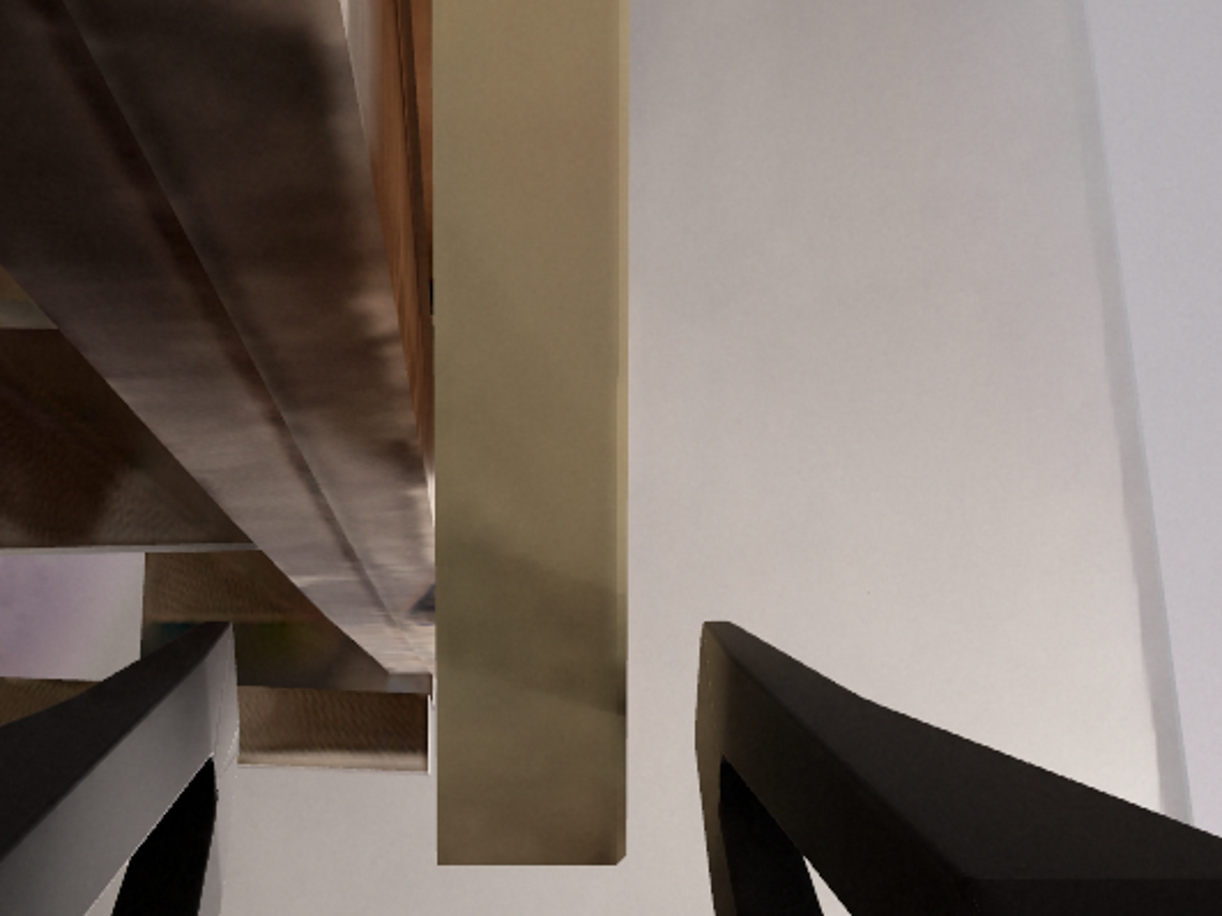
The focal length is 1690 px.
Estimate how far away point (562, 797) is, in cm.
15.5
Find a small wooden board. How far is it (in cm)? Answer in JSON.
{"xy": [509, 185], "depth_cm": 15.0}
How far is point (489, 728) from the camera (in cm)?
15.4
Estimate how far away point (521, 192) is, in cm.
15.0
